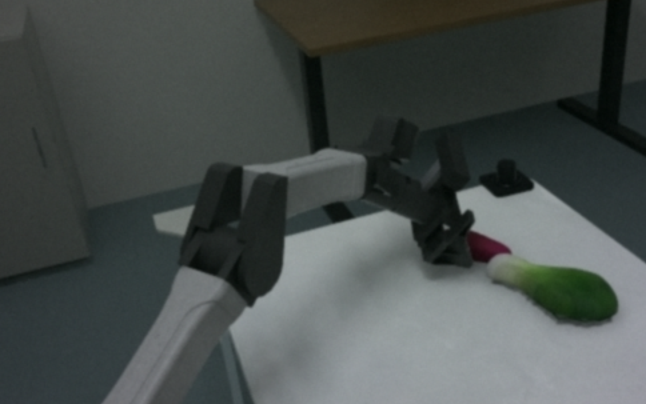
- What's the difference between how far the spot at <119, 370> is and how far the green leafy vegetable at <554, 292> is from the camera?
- 1.2 m
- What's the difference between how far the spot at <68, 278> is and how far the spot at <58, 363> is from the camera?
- 0.4 m
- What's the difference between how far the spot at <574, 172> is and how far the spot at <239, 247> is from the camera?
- 2.1 m
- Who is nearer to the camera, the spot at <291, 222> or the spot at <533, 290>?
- the spot at <533, 290>
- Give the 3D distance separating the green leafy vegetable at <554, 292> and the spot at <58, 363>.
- 1.7 m
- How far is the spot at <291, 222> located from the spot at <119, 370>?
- 0.9 m
